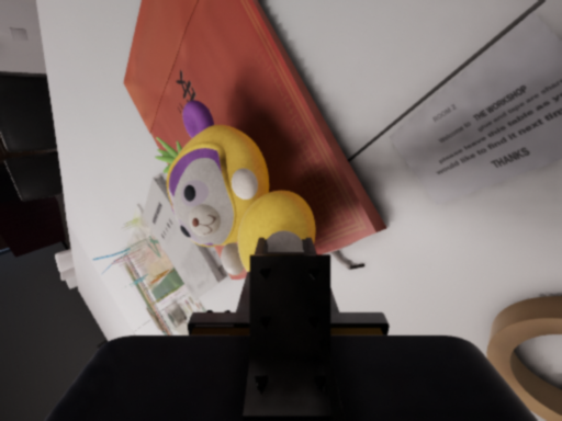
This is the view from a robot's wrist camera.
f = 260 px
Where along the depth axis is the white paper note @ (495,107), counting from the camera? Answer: approximately 165 millimeters
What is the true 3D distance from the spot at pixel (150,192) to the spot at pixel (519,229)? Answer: approximately 561 millimeters
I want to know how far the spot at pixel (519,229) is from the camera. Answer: approximately 181 millimeters
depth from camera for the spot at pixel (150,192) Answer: approximately 535 millimeters
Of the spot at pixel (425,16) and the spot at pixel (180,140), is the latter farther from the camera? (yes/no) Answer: yes
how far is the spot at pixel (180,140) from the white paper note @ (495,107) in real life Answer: approximately 368 millimeters
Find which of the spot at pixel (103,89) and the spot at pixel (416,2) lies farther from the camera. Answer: the spot at pixel (103,89)
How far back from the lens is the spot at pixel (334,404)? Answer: approximately 70 millimeters
